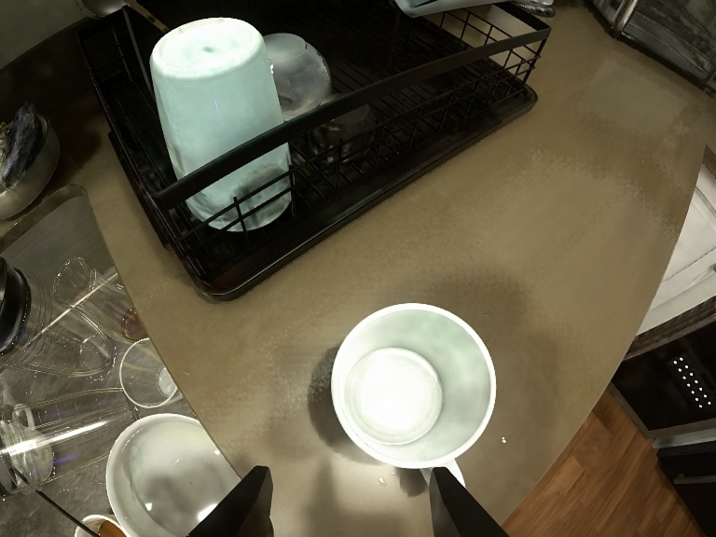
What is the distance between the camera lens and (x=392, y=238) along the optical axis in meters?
0.305

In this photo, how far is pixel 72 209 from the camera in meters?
0.335

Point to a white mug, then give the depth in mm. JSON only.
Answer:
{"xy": [408, 386], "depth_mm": 247}

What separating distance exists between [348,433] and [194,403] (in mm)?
126

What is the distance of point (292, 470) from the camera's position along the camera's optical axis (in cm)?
22.0

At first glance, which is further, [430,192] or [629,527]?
[629,527]

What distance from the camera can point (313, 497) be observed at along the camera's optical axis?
21.3 centimetres

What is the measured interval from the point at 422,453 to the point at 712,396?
4.196 ft

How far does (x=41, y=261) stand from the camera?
340 mm

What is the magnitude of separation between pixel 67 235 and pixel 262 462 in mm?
359

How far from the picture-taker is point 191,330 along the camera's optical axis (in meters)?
0.254

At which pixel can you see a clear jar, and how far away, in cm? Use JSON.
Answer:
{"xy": [70, 350], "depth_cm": 30.6}

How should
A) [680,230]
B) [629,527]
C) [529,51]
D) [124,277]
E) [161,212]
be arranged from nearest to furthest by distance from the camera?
1. [161,212]
2. [124,277]
3. [680,230]
4. [529,51]
5. [629,527]

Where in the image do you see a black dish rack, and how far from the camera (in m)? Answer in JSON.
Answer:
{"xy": [419, 75], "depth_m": 0.239}

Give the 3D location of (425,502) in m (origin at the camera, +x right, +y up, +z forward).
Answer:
(0.046, -0.161, 0.217)

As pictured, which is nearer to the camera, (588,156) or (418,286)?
(418,286)

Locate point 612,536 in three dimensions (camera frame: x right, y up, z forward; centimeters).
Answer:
(98.4, -103.4, 91.9)

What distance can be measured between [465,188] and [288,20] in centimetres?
36.2

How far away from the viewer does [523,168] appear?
0.360 metres

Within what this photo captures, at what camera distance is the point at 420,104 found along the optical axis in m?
0.273
